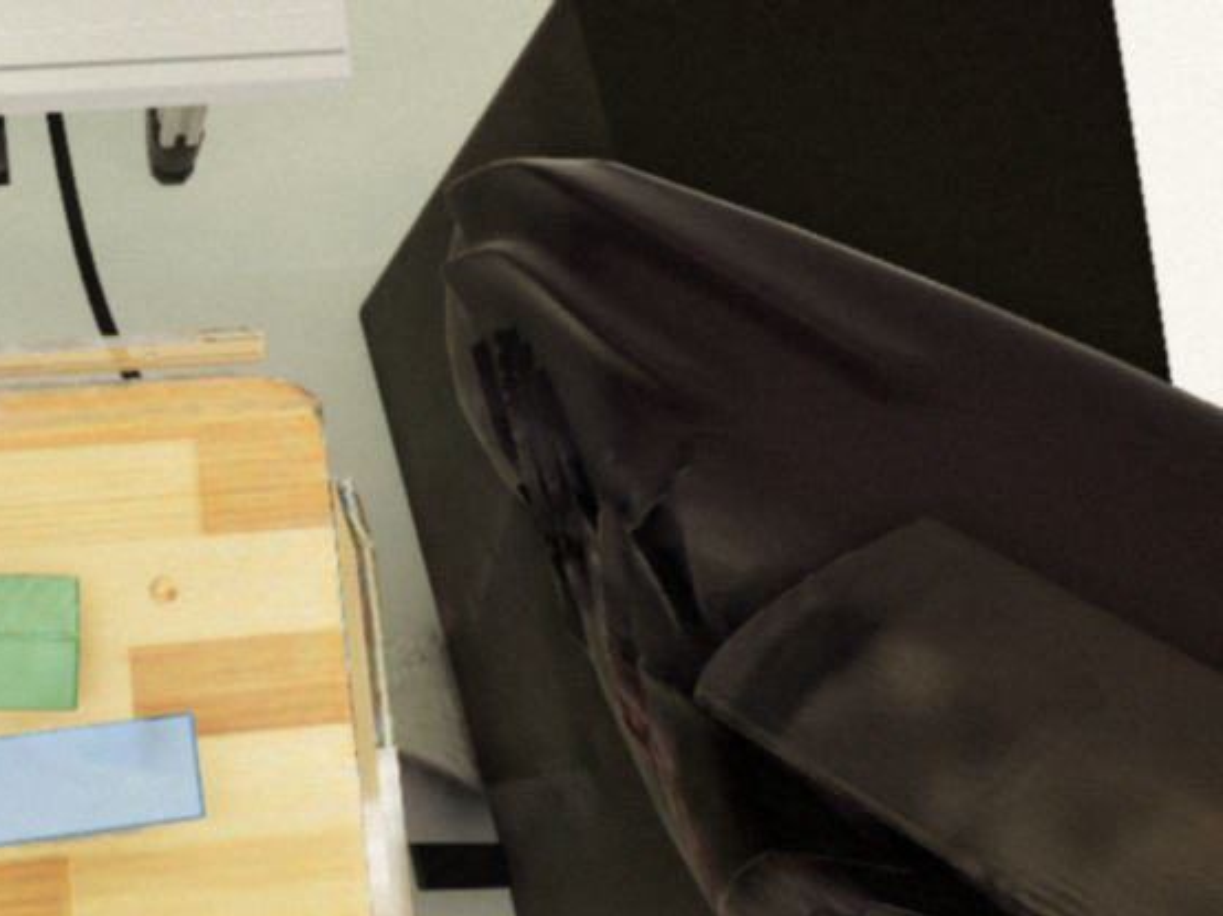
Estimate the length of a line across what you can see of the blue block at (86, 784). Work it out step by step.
Physical size ~ 2.9 cm
Edges: (79, 726), (93, 834)
Size in the image = sqrt((93 - 79)**2 + (834 - 726)**2) = 109 px
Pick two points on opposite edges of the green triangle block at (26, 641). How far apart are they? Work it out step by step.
Physical size ~ 4.0 cm
Edges: (26, 573), (26, 710)
Size in the image = 710 - 573 = 137 px
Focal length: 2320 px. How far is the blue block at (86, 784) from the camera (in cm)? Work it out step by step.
Distance from the camera = focal length * physical size / size in the image = 2320 * 2.9 / 109 = 61.7 cm
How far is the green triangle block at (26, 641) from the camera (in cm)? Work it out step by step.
Distance from the camera = focal length * physical size / size in the image = 2320 * 4.0 / 137 = 67.7 cm
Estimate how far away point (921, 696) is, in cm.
72.8
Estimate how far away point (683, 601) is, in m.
0.744
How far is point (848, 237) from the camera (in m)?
0.799
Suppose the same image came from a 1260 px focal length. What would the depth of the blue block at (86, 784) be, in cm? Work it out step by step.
Distance from the camera = focal length * physical size / size in the image = 1260 * 2.9 / 109 = 33.5 cm
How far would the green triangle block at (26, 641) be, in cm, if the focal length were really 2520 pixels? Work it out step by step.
Distance from the camera = focal length * physical size / size in the image = 2520 * 4.0 / 137 = 73.6 cm
